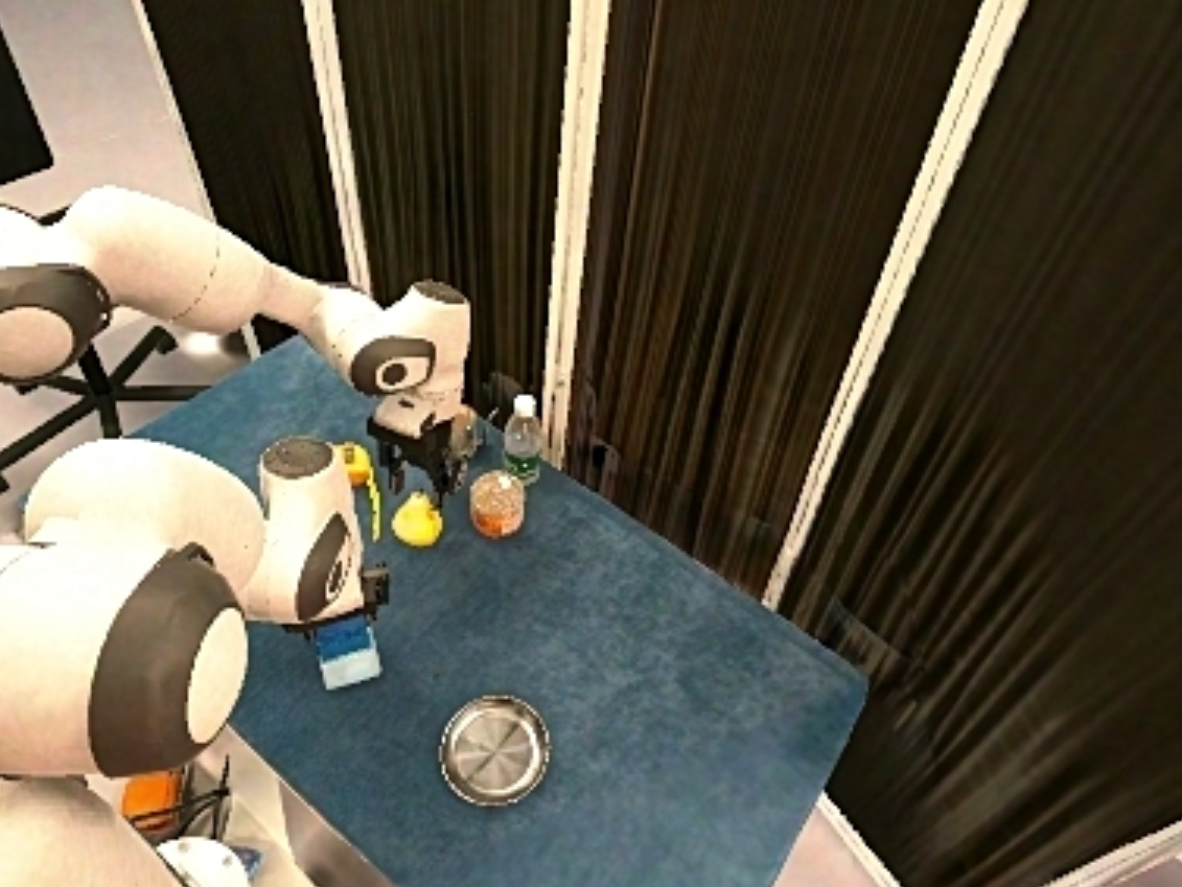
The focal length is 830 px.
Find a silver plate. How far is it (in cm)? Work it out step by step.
Position in the image: (493, 744)
Edge pixels: (438, 750), (548, 750)
Size in pixels = 548 - 438 = 110 px
Real size ≈ 13.9 cm
Distance = focal length · real size / size in pixels = 830 · 13.9 / 110 = 104.9 cm
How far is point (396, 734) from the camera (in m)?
1.06
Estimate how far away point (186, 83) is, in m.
1.66
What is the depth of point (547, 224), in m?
1.23
